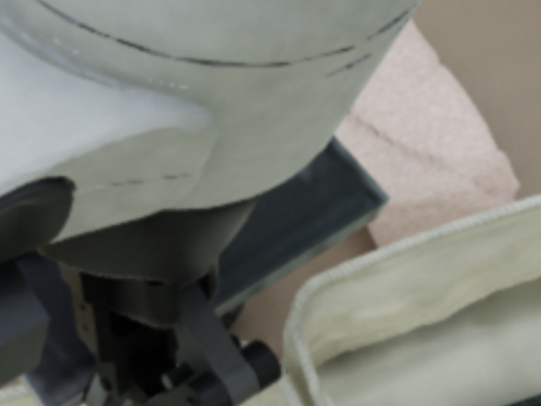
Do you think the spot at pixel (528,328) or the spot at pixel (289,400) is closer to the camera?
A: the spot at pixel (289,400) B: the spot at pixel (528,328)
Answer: A
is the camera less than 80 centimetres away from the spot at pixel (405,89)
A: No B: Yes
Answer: B
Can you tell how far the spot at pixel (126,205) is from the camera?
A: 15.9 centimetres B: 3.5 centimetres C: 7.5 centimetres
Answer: A
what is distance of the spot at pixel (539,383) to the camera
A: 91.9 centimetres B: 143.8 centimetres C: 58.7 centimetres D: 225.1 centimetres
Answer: C
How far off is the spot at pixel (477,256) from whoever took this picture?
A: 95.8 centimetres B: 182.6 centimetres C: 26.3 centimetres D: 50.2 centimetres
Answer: D
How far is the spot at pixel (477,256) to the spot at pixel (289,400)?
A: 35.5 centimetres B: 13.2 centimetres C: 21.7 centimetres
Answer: B
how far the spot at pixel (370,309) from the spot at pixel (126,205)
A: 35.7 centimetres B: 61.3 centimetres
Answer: A
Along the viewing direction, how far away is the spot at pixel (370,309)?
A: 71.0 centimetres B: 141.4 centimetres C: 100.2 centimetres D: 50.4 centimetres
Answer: D
